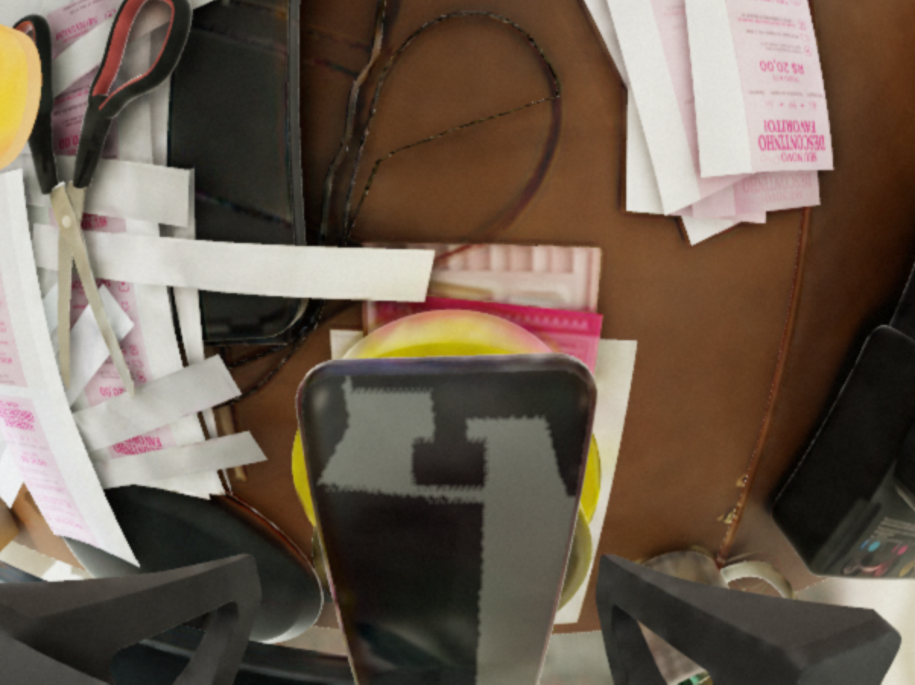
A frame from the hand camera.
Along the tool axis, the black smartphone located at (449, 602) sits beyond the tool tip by three centimetres.
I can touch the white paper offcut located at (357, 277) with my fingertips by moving four centimetres left, eight centimetres up and ten centimetres forward.
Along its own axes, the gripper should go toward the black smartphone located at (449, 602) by one centimetre right and three centimetres down.
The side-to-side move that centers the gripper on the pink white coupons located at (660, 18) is ten centimetres right.
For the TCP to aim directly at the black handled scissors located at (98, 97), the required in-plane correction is fifteen centimetres left and sixteen centimetres up.
